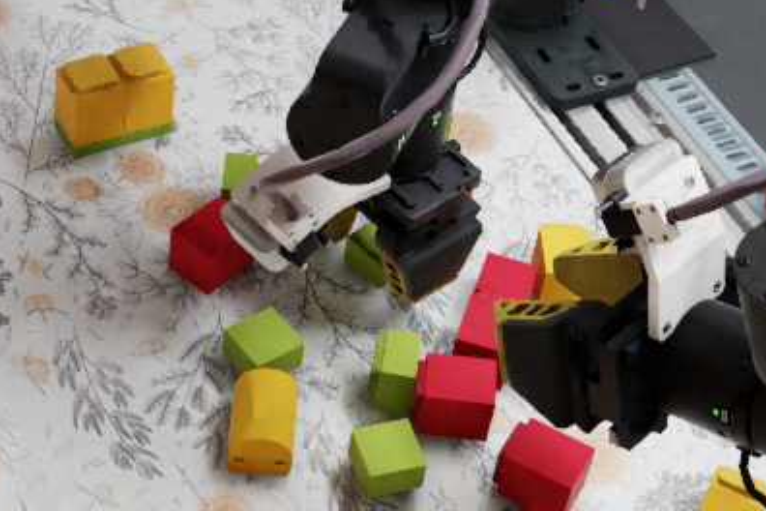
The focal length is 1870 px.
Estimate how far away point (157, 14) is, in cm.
125.2
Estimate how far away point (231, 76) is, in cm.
121.7
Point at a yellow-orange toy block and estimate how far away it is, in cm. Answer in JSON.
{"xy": [258, 409], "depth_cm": 97.3}
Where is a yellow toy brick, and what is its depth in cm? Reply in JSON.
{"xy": [84, 82], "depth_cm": 111.0}
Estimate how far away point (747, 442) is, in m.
0.832
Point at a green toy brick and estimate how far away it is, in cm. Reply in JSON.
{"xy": [374, 461], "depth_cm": 97.1}
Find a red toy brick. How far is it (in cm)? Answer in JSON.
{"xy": [527, 477], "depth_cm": 98.1}
